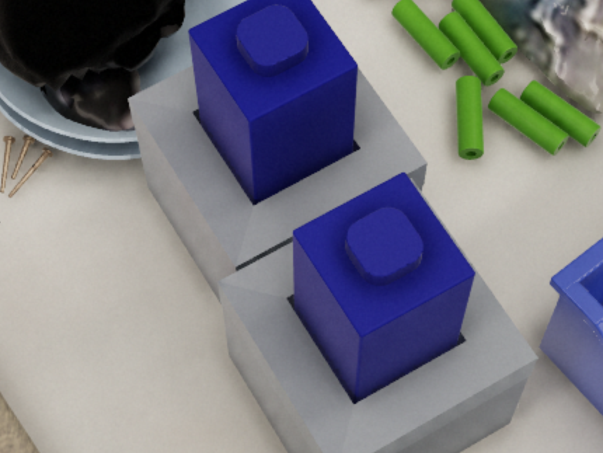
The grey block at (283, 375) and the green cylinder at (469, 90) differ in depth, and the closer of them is the grey block.
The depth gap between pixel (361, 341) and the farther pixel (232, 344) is twelve centimetres.
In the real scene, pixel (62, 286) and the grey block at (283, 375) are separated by fifteen centimetres, point to point.
